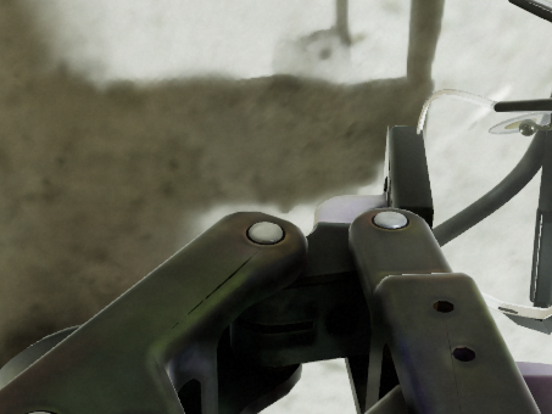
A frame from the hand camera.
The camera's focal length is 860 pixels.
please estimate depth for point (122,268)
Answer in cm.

23.1

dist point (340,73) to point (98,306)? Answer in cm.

9.3

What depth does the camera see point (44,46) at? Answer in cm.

19.4

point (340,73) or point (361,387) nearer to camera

point (361,387)

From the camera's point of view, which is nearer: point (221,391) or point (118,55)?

point (221,391)

